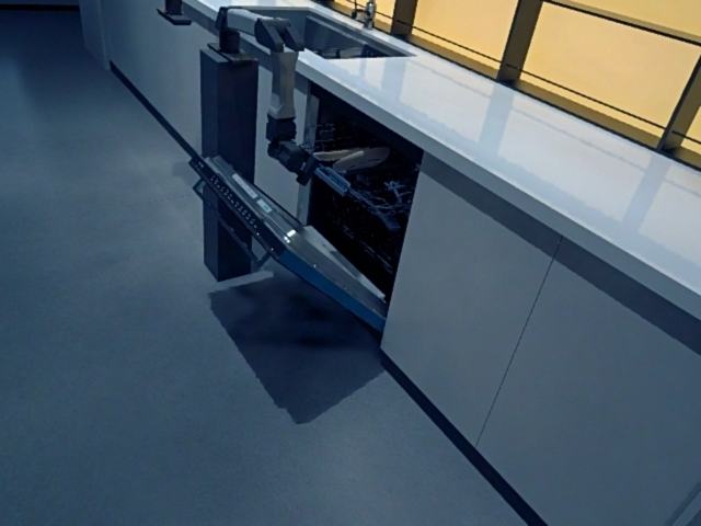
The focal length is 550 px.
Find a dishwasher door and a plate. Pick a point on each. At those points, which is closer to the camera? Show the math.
Dishwasher door: at (248, 198), depth: about 152.7 cm
Plate: at (381, 152), depth: about 172.4 cm
Compare the depths: 152.7 < 172.4
Closer: dishwasher door
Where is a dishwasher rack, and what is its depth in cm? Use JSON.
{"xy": [366, 187], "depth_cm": 180.4}
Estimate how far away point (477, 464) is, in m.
1.581
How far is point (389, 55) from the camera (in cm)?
215.7
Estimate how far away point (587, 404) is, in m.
1.196
